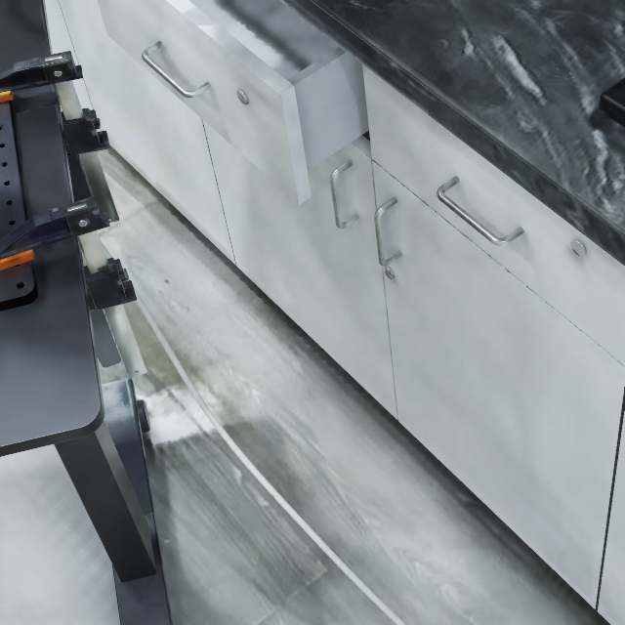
**Pixel (128, 187) to the cabinet door located at (550, 475), how far?**
I'd say 107 cm.

**how far between pixel (617, 217) and pixel (278, 4)**
Looks like 67 cm.

**What is the distance between the camera and pixel (278, 4)?**
The depth is 175 cm.

**Tell me which of pixel (81, 616) and the cabinet door located at (550, 475) is more distant from the lens.**
That's pixel (81, 616).

**Depth reading at pixel (408, 226)?**
It's roughly 163 cm from the lens.

**How far are pixel (604, 193) and pixel (408, 226) from each other?**
Roughly 40 cm.

